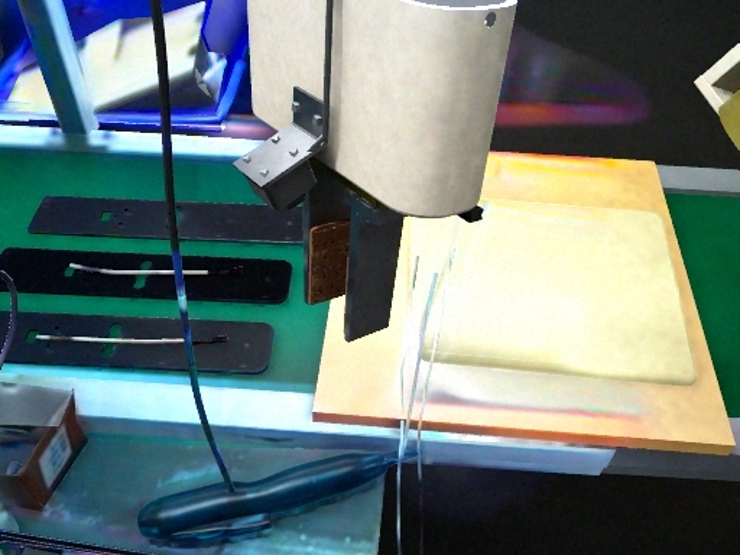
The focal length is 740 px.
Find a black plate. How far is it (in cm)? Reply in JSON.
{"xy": [38, 276], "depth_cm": 91.4}
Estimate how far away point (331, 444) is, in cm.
78.3
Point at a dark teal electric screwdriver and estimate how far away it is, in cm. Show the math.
Position in the image: (198, 509)
Edge pixels: (139, 529), (385, 473)
Apparent size = sqrt((385 - 139)^2 + (529 - 473)^2) = 252 px
Physical size: about 24.1 cm
Distance from the camera = focal length * physical size / apparent size = 740 * 24.1 / 252 = 70.8 cm
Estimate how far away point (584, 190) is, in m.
1.000
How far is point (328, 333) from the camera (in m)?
0.828
